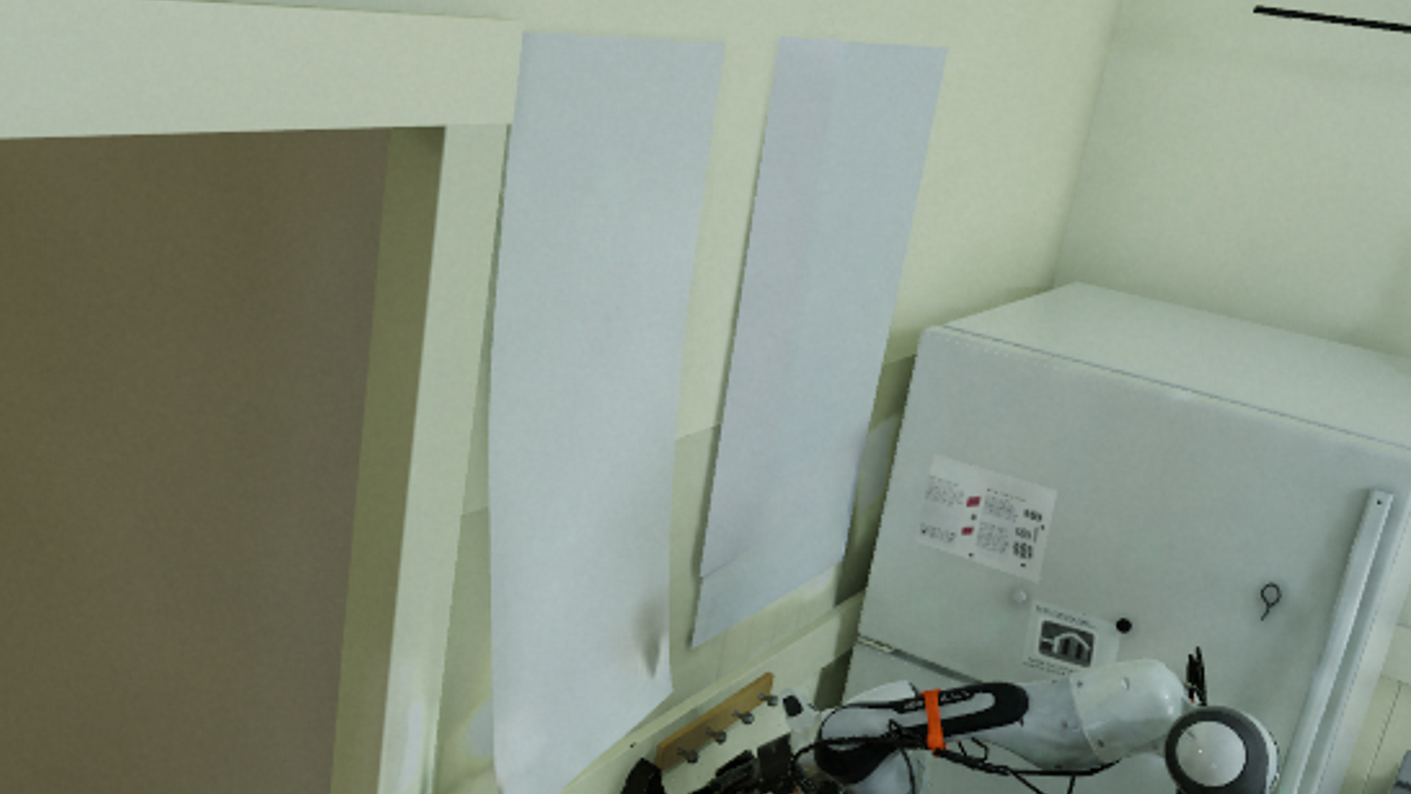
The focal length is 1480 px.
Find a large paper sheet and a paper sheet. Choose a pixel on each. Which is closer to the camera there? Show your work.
Large paper sheet: at (567, 259), depth: about 152.4 cm
Paper sheet: at (848, 358), depth: about 221.6 cm
Compare the depths: 152.4 < 221.6
Closer: large paper sheet
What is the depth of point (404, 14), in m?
1.208
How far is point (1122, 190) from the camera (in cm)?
285.4
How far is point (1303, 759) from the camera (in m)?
2.034
